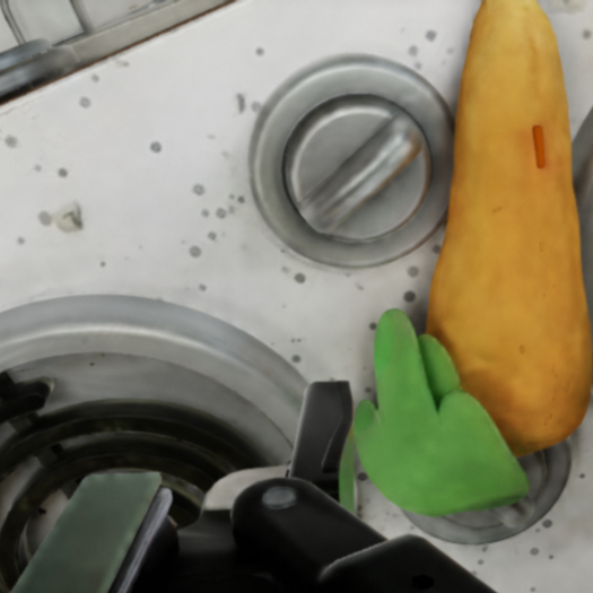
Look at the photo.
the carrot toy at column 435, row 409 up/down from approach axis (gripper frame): down by 2.6 cm
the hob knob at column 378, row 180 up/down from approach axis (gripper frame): up by 2.8 cm
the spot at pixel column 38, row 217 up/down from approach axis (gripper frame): up by 1.6 cm
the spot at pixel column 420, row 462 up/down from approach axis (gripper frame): down by 4.1 cm
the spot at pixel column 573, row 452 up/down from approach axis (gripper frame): down by 5.9 cm
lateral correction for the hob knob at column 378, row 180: left by 3.3 cm
